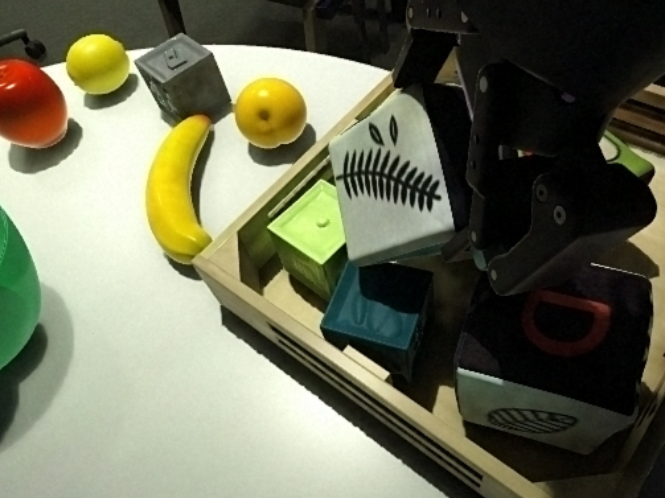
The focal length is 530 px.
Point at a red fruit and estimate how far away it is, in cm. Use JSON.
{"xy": [24, 101], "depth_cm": 46.5}
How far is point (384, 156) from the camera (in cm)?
26.7
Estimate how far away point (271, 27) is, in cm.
193.8
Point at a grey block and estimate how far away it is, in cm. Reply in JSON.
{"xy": [189, 81], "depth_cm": 47.6}
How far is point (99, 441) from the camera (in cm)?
34.6
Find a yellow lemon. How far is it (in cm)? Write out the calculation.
Location: (85, 68)
Endpoints: (98, 34), (98, 93)
Apparent size = 93 - 34 = 59 px
Physical size ≈ 5.6 cm
Distance = focal length * physical size / apparent size = 530 * 5.6 / 59 = 50.3 cm
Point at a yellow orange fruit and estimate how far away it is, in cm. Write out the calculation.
Location: (259, 118)
Endpoints: (234, 112), (306, 112)
Apparent size = 306 - 234 = 72 px
Physical size ≈ 6.0 cm
Distance = focal length * physical size / apparent size = 530 * 6.0 / 72 = 44.2 cm
